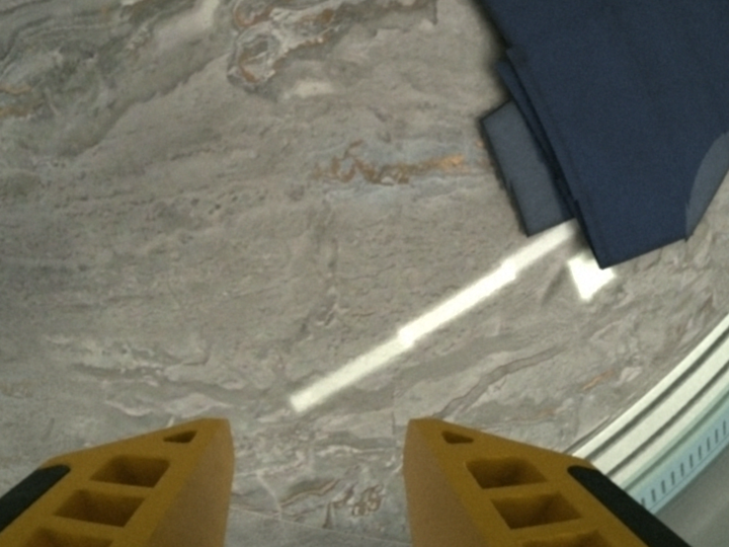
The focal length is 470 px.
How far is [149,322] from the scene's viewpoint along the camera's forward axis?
0.661 feet

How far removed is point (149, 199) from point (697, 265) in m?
0.328

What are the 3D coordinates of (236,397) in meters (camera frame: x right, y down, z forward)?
(-0.061, 0.060, 0.217)

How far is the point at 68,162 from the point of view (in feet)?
0.590

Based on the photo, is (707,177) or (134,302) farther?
(707,177)

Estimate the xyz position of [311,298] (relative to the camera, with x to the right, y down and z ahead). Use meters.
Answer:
(-0.024, 0.012, 0.215)

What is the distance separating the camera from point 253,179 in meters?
0.200

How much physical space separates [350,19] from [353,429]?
19.9 cm

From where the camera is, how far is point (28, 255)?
183 mm

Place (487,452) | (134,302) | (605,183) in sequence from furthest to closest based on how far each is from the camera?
(605,183), (134,302), (487,452)

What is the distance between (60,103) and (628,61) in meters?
0.286

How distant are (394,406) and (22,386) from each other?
7.72 inches

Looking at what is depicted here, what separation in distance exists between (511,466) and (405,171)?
0.527 ft

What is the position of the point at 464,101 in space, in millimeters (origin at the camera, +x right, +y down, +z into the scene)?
(49, -82, 212)

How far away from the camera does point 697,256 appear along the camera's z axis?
26.2cm

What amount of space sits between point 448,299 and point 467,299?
0.033ft

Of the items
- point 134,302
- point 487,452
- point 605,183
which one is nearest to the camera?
point 487,452

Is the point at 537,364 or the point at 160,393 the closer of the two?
the point at 160,393

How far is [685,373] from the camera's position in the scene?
0.291 meters

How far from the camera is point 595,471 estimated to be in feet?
0.211

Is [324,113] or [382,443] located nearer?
[324,113]

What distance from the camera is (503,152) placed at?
0.215m

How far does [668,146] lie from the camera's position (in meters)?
0.227
